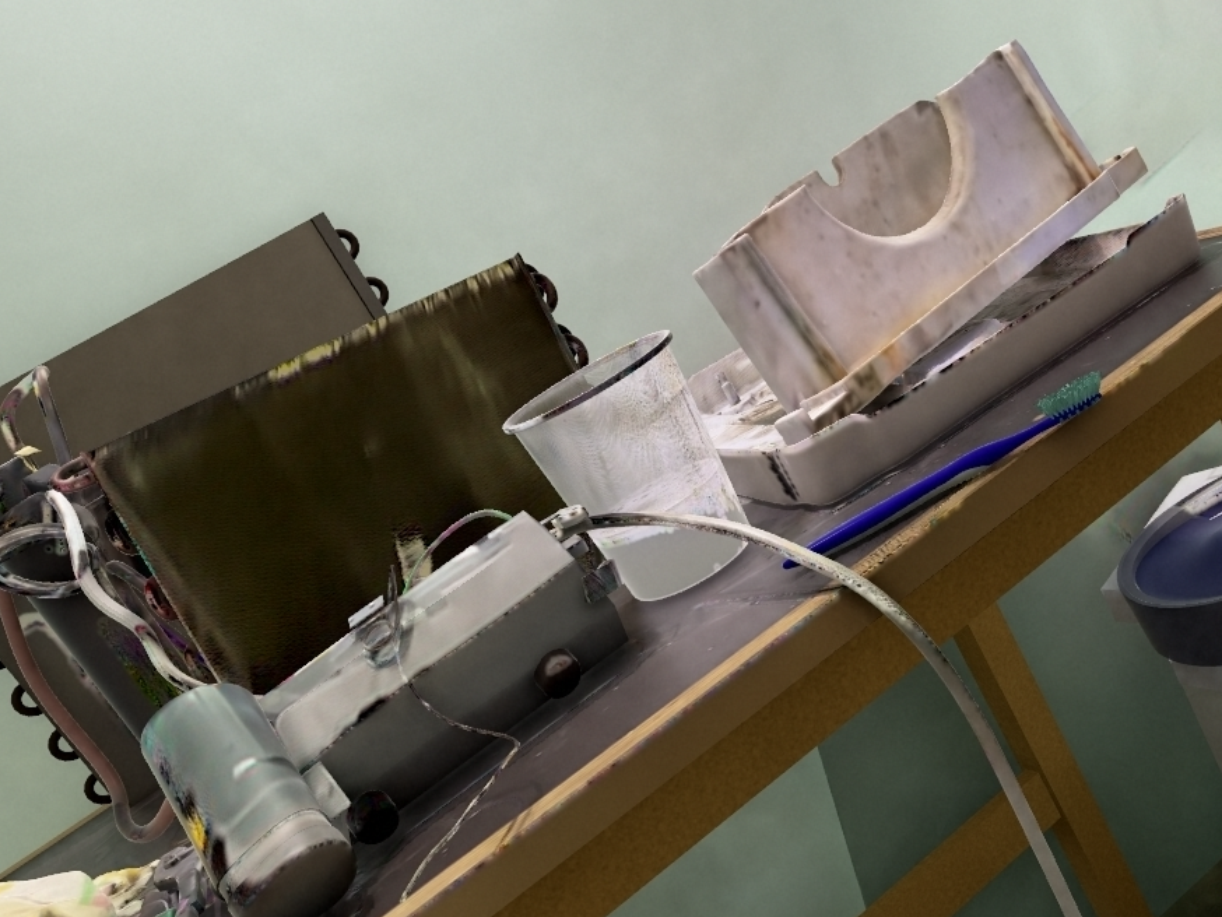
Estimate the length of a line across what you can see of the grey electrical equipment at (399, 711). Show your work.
Real size ~ 24.7 cm
Edge pixels: (191, 841), (620, 574)
Size in the image = sqrt((620 - 191)**2 + (841 - 574)**2) = 505 px
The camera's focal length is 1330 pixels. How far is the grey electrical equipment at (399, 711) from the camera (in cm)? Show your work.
Depth = focal length * real size / size in the image = 1330 * 24.7 / 505 = 65.1 cm
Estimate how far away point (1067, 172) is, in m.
0.991
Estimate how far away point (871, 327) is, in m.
0.904
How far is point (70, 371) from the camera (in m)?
0.968
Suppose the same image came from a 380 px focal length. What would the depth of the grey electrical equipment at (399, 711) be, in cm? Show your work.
Depth = focal length * real size / size in the image = 380 * 24.7 / 505 = 18.6 cm
